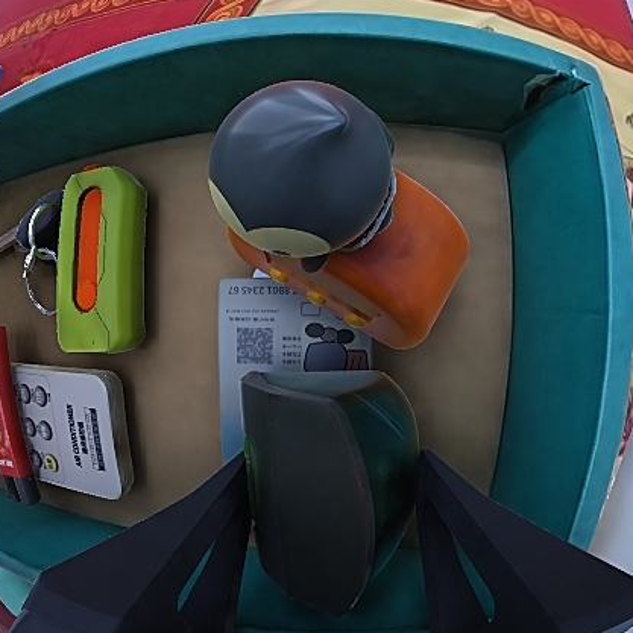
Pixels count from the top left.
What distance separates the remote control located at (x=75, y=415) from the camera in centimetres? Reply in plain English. In camera coordinates, the remote control located at (x=75, y=415) has a depth of 11.7 cm.
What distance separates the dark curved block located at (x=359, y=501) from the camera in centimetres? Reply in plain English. In camera coordinates, the dark curved block located at (x=359, y=501) has a depth of 6.6 cm.
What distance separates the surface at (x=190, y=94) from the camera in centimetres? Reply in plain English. In camera coordinates, the surface at (x=190, y=94) has a depth of 10.1 cm.
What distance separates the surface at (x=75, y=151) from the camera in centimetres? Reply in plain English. In camera coordinates, the surface at (x=75, y=151) has a depth of 12.3 cm.
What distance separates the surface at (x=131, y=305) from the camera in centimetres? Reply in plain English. In camera coordinates, the surface at (x=131, y=305) has a depth of 11.6 cm.
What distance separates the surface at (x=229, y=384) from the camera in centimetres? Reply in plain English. In camera coordinates, the surface at (x=229, y=384) has a depth of 12.6 cm.
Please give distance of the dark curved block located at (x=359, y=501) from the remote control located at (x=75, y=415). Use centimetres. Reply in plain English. Measured point to point, the dark curved block located at (x=359, y=501) and the remote control located at (x=75, y=415) are 11.6 cm apart.
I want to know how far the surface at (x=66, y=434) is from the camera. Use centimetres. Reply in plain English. The surface at (x=66, y=434) is at a depth of 11.7 cm.
